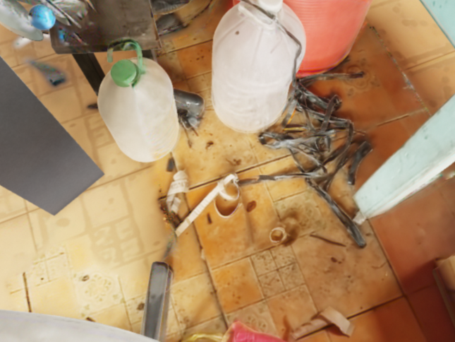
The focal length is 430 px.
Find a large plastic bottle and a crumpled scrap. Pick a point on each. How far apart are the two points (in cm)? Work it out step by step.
Large plastic bottle: at (150, 136), depth ~ 83.3 cm
Crumpled scrap: at (181, 180), depth ~ 95.8 cm
Gap in the image plane ~ 10.9 cm
Depth gap = 95.8 - 83.3 = 12.5 cm
Straight-line distance = sqrt(gap in the image plane**2 + depth gap**2) = sqrt(10.9**2 + 12.5**2) = 16.6 cm
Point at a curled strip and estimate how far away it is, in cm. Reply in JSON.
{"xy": [217, 189], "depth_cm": 94.8}
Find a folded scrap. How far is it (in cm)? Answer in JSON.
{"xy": [335, 315], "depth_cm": 85.8}
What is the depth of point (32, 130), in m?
0.682
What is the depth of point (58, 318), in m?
0.295
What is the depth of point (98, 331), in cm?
28.7
